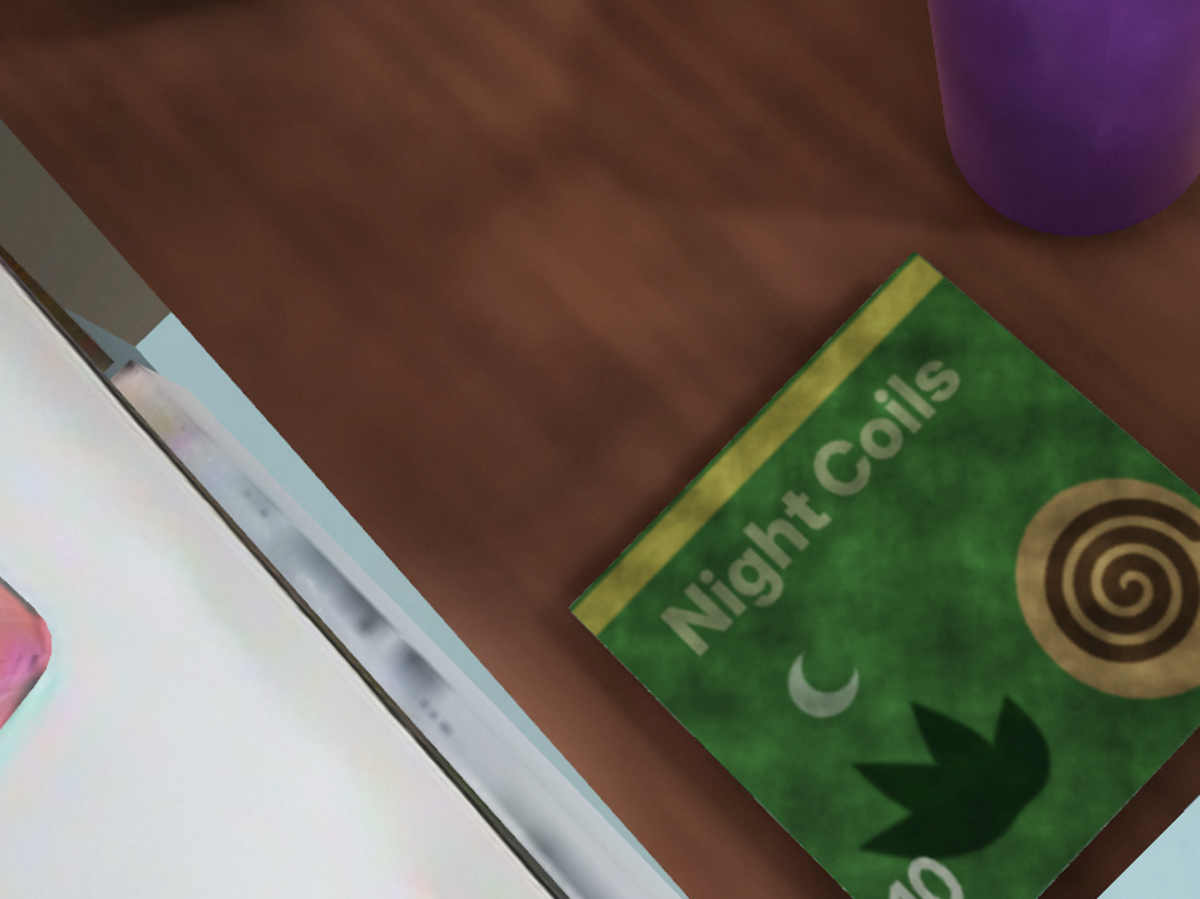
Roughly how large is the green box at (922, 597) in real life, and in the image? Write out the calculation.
Real size ≈ 13.9 cm
Opposite edges: (743, 428), (1133, 796)
Size in pixels = √((1133 − 743)² + (796 − 428)²) = 536 px
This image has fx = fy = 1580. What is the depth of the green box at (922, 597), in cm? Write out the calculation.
Depth = focal length × real size ÷ size in pixels = 1580 × 13.9 ÷ 536 = 41.0 cm
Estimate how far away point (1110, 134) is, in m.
0.385
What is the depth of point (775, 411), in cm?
42.9
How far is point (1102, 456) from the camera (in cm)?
41.3
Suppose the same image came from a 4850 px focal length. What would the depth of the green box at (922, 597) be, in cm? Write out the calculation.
Depth = focal length × real size ÷ size in pixels = 4850 × 13.9 ÷ 536 = 125.8 cm
